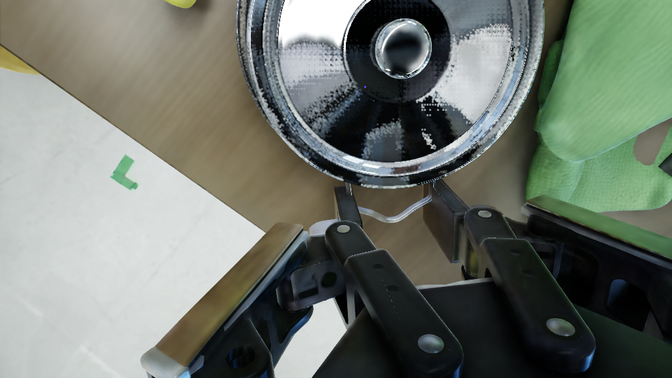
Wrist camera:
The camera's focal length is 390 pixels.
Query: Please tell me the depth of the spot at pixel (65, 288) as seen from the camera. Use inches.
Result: 39.8in
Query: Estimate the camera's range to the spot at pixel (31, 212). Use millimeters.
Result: 921mm
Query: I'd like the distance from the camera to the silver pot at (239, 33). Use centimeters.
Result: 12.5cm
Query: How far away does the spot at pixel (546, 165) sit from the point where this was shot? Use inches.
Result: 7.2in
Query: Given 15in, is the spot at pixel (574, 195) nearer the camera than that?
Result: yes
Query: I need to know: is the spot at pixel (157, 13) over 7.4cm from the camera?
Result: yes
